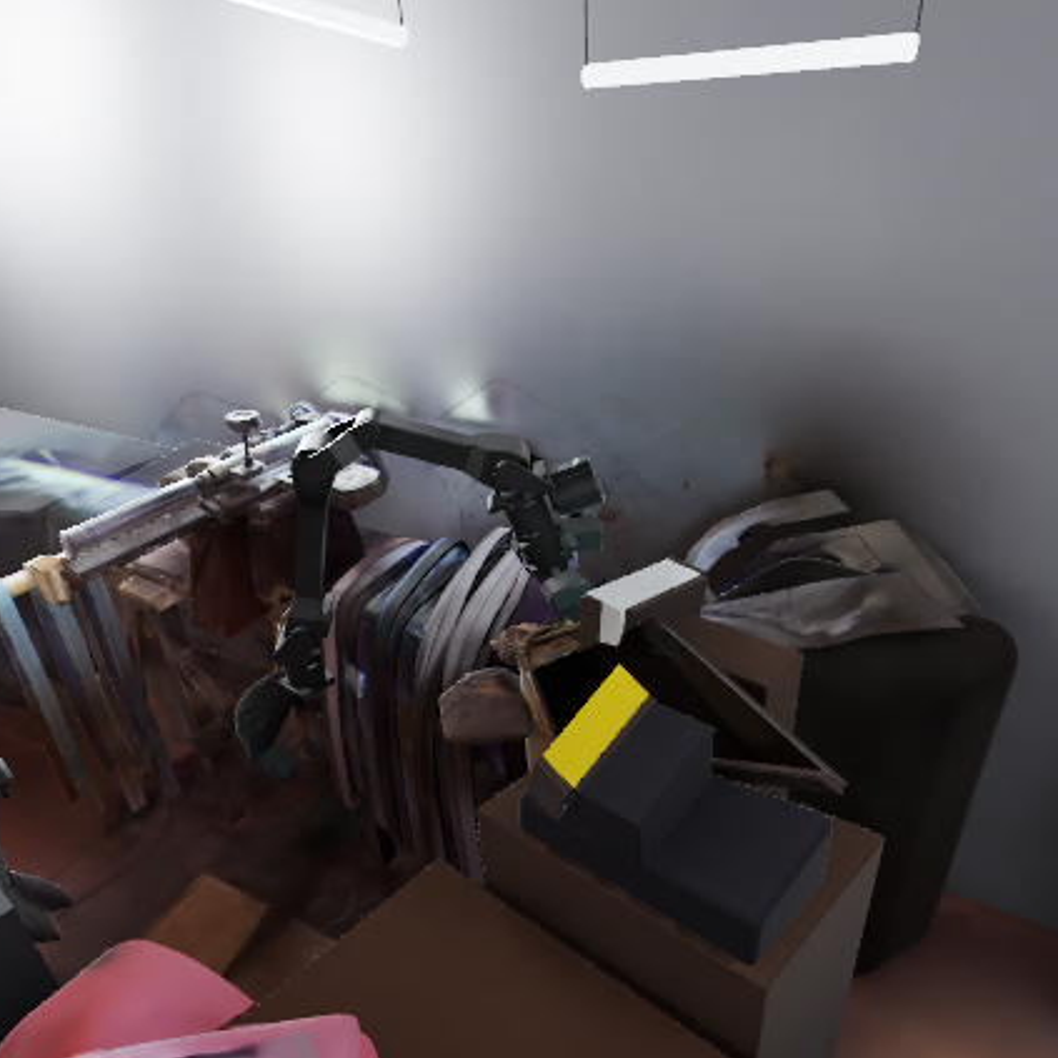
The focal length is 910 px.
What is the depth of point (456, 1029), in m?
1.003
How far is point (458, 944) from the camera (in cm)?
109.6
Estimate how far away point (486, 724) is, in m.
1.332
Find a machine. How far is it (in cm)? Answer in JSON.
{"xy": [238, 541], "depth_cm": 166.2}
